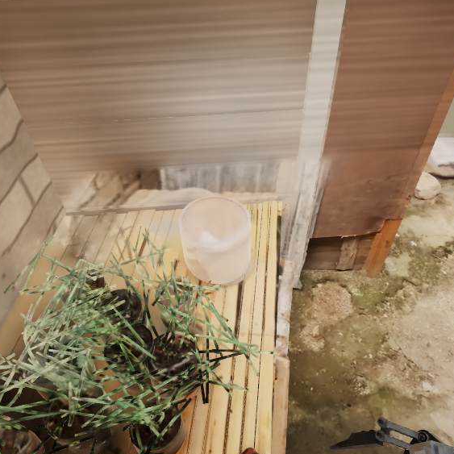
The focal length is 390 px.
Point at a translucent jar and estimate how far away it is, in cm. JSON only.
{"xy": [208, 237], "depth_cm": 73.5}
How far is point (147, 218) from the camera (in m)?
0.94
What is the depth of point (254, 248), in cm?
86.5
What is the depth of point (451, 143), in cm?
163.0
